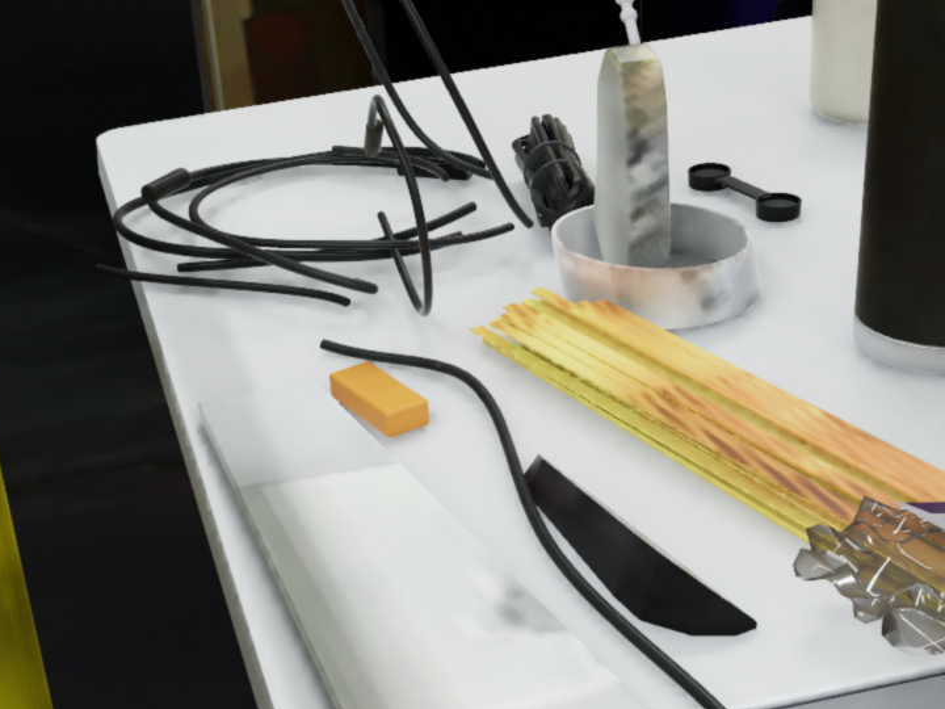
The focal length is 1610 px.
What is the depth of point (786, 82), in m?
1.091
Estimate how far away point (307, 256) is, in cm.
87.3
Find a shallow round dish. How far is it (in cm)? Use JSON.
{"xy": [679, 255], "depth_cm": 84.7}
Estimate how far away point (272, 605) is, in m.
0.605
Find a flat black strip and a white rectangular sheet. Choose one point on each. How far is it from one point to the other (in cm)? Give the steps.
Flat black strip: at (680, 601), depth ≈ 56.0 cm
White rectangular sheet: at (448, 636), depth ≈ 56.1 cm
Offset in the image plane ≈ 8.2 cm
Depth offset = 56.1 - 56.0 = 0.1 cm
Total distance = sqrt(offset in the image plane^2 + depth offset^2) = sqrt(8.2^2 + 0.1^2) = 8.2 cm
